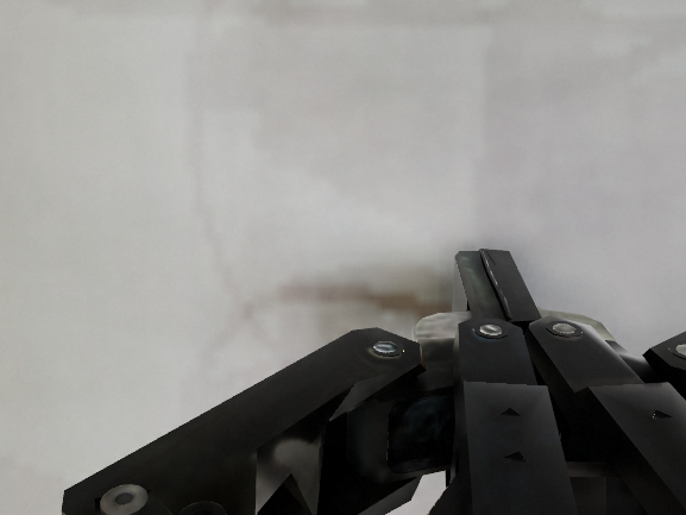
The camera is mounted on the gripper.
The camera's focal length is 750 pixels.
Operator: How far back is the point at (326, 274) relative to the point at (422, 320), as seen by the camera? Report lengths in mm.
Robot: 54
Operator: How far back is the point at (557, 90) relative to the point at (671, 510), as seen by the camera? Report lengths in mm.
Robot: 74
Operator: How far back is the point at (55, 234) relative to the point at (321, 238), as seen by the camera? Report lengths in mm.
Robot: 47
Operator: the depth at the point at (124, 203)? Report lengths in mm.
Robot: 220
Operator: need distance the point at (557, 90) to the point at (321, 238)
Report lengths in mm.
Robot: 68
Operator: Tell me the distance between the point at (326, 274) and the point at (422, 320). Report lengths in mm.
Robot: 58
